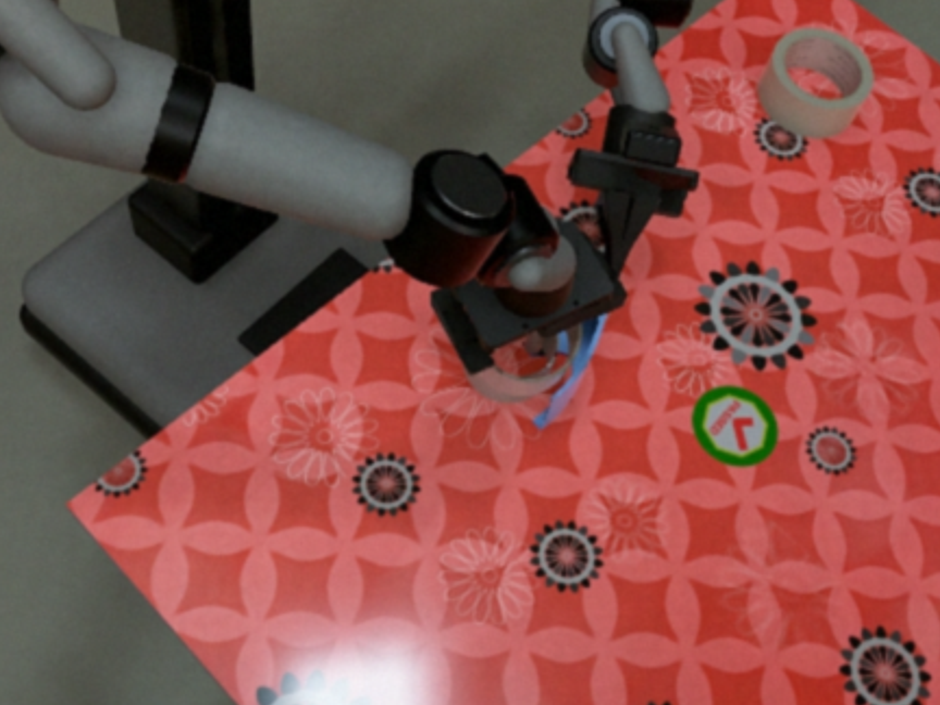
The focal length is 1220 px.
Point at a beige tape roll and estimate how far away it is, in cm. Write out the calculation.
Position in the image: (854, 79)
Opposite edges: (791, 132), (839, 35)
Apparent size = √((839 - 791)² + (132 - 35)²) = 108 px
Real size ≈ 11.1 cm
Depth = focal length × real size / apparent size = 1220 × 11.1 / 108 = 125.4 cm
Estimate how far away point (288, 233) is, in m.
1.700
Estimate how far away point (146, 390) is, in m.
1.570
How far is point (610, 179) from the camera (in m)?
0.979
